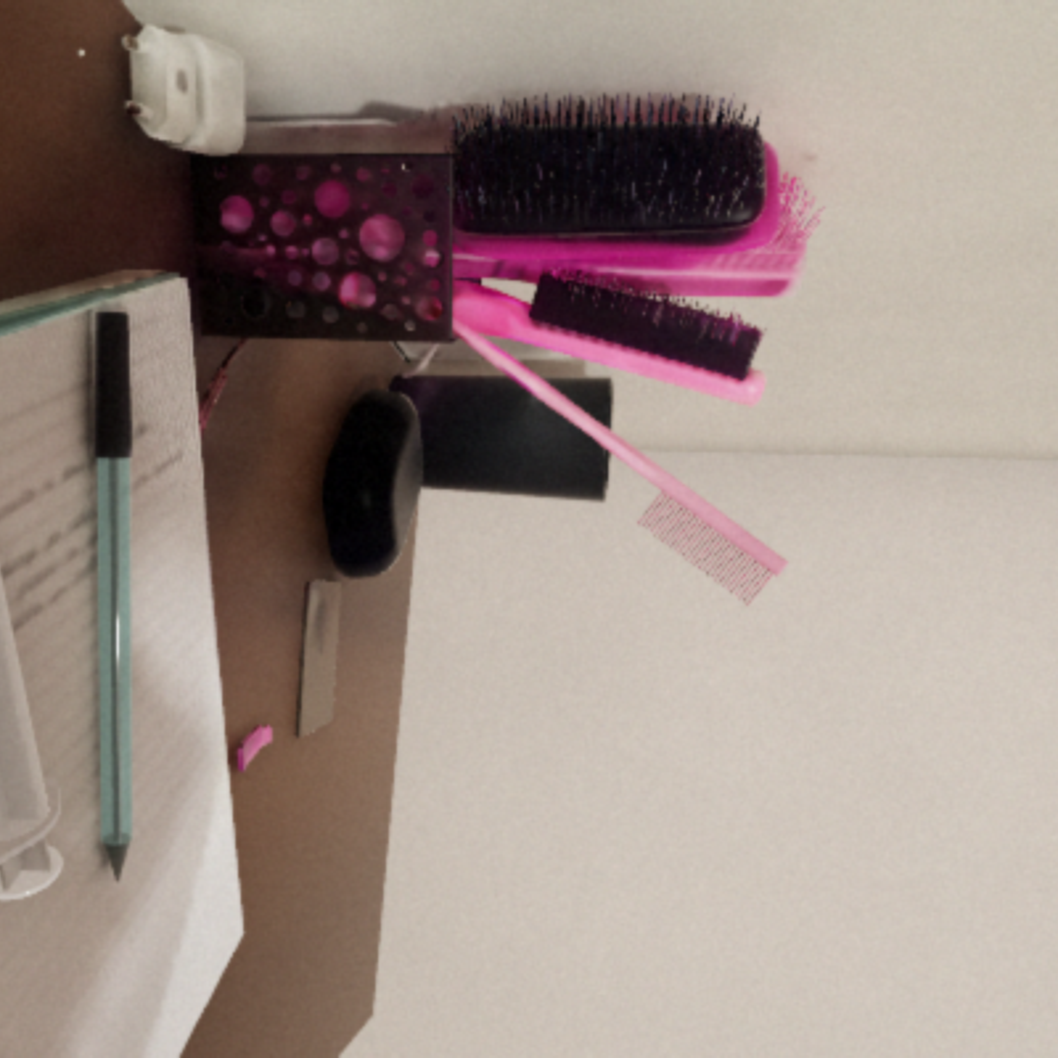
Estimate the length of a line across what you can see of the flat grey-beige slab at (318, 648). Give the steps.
True size ≈ 8.2 cm
Edge pixels: (313, 729), (323, 582)
Size in pixels = sqrt((323 - 313)^2 + (729 - 582)^2) = 147 px
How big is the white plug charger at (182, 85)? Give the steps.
True size ≈ 3.7 cm
Edge pixels: (182, 35), (182, 147)
Size in pixels = 147 - 35 = 112 px
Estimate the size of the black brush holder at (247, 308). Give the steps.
True size ≈ 10.2 cm
Edge pixels: (195, 248), (452, 248)
Size in pixels = 452 - 195 = 257 px
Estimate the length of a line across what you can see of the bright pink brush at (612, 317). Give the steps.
True size ≈ 3.3 cm
Edge pixels: (600, 364), (623, 280)
Size in pixels = sqrt((623 - 600)^2 + (364 - 280)^2) = 87 px
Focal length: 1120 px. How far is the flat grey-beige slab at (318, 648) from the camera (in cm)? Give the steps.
Depth = focal length * true size / size in pixels = 1120 * 8.2 / 147 = 62.5 cm
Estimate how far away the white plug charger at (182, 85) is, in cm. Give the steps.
Depth = focal length * true size / size in pixels = 1120 * 3.7 / 112 = 37.0 cm
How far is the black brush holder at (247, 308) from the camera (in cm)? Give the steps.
Depth = focal length * true size / size in pixels = 1120 * 10.2 / 257 = 44.5 cm
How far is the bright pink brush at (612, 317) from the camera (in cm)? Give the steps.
Depth = focal length * true size / size in pixels = 1120 * 3.3 / 87 = 42.5 cm
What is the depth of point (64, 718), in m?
0.316
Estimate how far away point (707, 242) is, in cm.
40.4
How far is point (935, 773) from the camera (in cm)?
99.4
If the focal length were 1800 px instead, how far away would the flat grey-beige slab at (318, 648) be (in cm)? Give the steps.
Depth = focal length * true size / size in pixels = 1800 * 8.2 / 147 = 100.4 cm
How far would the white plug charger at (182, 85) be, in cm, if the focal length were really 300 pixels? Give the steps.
Depth = focal length * true size / size in pixels = 300 * 3.7 / 112 = 9.9 cm
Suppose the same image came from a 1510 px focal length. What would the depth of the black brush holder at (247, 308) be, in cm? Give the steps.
Depth = focal length * true size / size in pixels = 1510 * 10.2 / 257 = 59.9 cm
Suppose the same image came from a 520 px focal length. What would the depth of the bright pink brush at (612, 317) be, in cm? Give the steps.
Depth = focal length * true size / size in pixels = 520 * 3.3 / 87 = 19.7 cm
